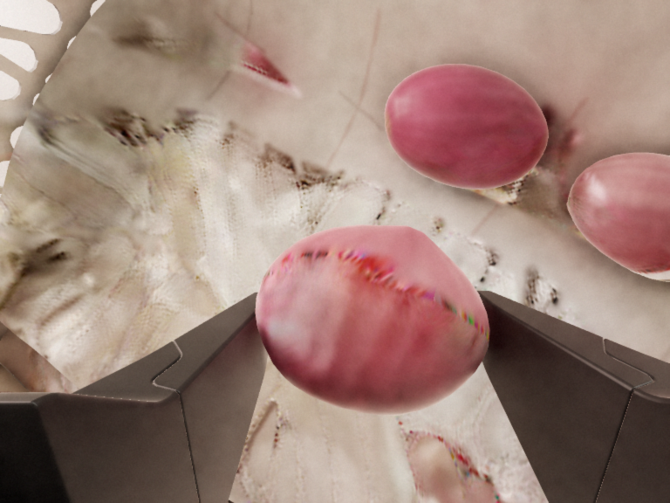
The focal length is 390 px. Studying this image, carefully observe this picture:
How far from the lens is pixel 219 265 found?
19.3cm

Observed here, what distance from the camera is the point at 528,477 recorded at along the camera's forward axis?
140mm

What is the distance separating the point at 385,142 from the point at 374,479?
14.5 centimetres

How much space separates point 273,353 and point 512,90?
0.118m

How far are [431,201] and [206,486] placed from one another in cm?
14.0

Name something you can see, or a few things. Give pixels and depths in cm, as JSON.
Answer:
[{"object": "onion", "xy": [405, 296], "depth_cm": 7.3}]

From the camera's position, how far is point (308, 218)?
0.611 ft

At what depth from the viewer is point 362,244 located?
0.079 metres

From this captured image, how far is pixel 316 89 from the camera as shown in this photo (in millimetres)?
195

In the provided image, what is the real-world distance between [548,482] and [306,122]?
171mm

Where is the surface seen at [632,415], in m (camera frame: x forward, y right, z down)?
(0.056, 0.043, 0.023)

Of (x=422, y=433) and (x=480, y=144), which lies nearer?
(x=480, y=144)

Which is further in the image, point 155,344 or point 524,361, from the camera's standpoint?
point 155,344

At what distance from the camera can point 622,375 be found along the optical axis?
2.34 inches

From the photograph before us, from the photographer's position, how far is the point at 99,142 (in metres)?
0.191

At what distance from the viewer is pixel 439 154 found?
0.451 feet

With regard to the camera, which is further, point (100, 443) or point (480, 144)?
point (480, 144)

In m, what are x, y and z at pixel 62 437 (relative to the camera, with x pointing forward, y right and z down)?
(0.035, -0.024, 0.017)
